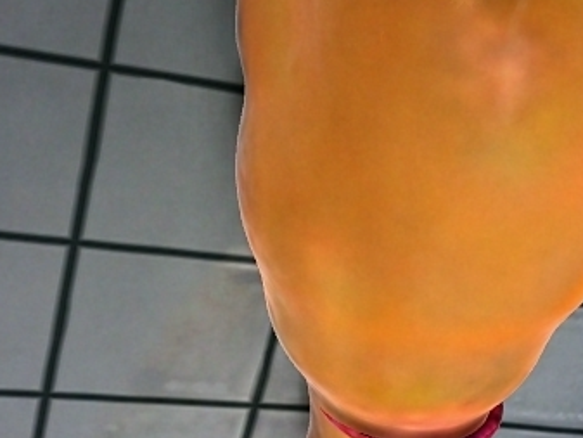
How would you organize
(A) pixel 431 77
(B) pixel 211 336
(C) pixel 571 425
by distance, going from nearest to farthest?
(A) pixel 431 77, (B) pixel 211 336, (C) pixel 571 425

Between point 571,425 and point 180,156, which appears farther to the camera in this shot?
point 571,425

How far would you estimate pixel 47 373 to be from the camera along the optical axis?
24.0cm

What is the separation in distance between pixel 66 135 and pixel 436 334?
8.1cm

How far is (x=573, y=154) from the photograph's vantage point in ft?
0.53

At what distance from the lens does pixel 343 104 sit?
6.66 inches

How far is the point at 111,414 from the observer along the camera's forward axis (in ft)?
0.82

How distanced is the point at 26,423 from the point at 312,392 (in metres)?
0.06

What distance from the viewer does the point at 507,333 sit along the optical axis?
19.0 centimetres

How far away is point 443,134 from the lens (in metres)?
0.16

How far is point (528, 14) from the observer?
0.487 feet

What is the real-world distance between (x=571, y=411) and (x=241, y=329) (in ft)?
0.29

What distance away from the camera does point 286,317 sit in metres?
0.21

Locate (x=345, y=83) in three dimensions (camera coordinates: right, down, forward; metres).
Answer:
(0.008, -0.020, 0.167)

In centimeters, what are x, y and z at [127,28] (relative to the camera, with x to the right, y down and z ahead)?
(-3.0, -3.5, 20.9)

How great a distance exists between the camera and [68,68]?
8.28 inches

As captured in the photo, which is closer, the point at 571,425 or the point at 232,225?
the point at 232,225

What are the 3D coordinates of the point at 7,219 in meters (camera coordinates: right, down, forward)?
(-0.055, 0.000, 0.222)

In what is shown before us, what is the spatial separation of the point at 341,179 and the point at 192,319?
7.7 centimetres

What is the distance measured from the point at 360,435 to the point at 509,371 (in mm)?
33

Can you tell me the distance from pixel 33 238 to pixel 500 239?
0.322 feet

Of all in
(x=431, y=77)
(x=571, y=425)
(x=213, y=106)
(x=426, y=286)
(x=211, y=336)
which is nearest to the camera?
(x=431, y=77)
